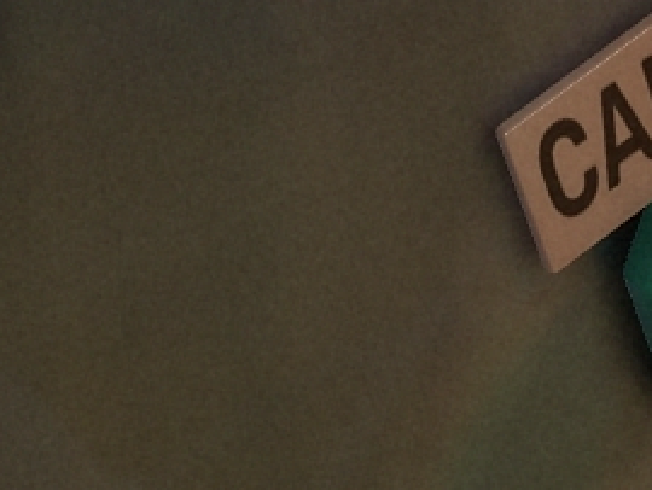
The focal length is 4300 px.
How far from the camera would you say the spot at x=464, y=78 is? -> approximately 77.6 cm
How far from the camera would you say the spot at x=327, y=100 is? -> approximately 75.7 cm
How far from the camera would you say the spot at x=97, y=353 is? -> approximately 75.7 cm
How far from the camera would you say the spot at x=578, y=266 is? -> approximately 82.6 cm
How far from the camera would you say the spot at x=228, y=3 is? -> approximately 72.9 cm
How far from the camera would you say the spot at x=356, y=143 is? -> approximately 76.8 cm
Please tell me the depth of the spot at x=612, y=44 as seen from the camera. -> approximately 79.3 cm
